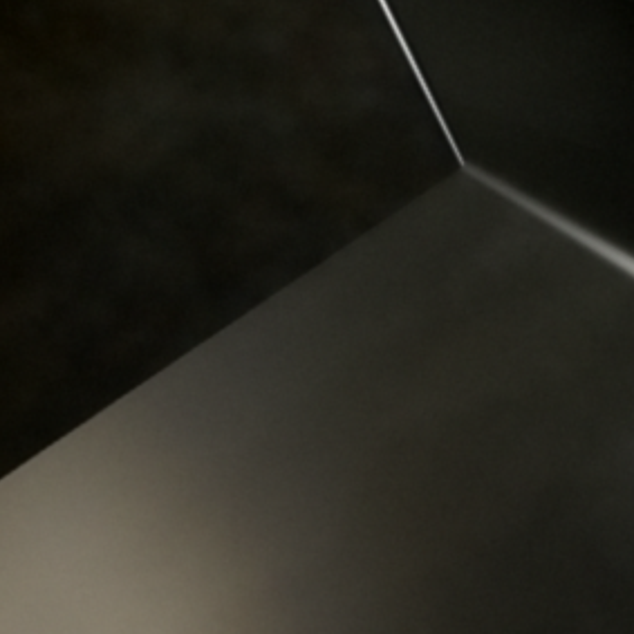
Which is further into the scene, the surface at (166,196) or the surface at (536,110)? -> It's the surface at (536,110).
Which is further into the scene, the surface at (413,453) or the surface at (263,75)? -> It's the surface at (413,453).
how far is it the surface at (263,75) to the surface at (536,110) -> Straight line: 0.192 m.
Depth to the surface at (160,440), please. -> It's 0.588 m away.
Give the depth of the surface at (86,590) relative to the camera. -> Its depth is about 0.603 m.
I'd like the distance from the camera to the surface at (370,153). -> Its depth is about 0.549 m.
